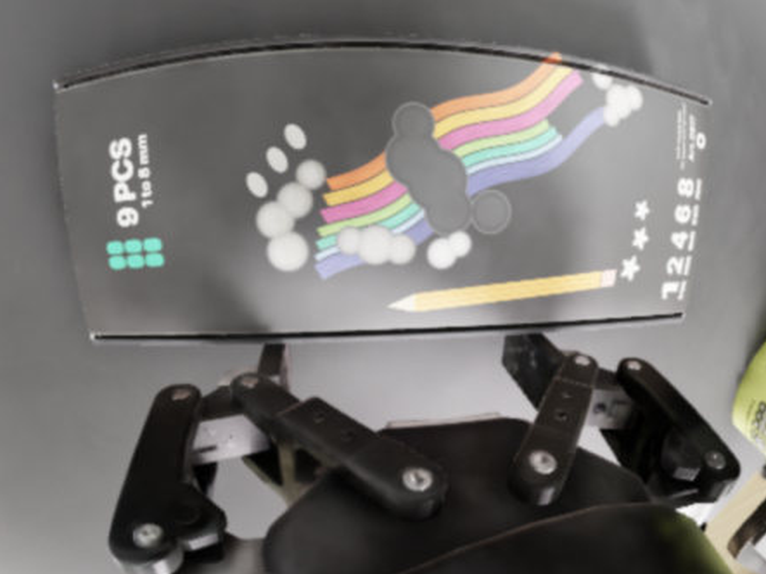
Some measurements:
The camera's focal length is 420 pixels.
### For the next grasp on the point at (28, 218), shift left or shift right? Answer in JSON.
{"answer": "left"}

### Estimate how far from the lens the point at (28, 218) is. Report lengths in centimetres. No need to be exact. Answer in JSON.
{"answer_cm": 16}

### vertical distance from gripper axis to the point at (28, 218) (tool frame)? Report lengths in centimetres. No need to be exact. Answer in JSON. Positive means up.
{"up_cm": 5}

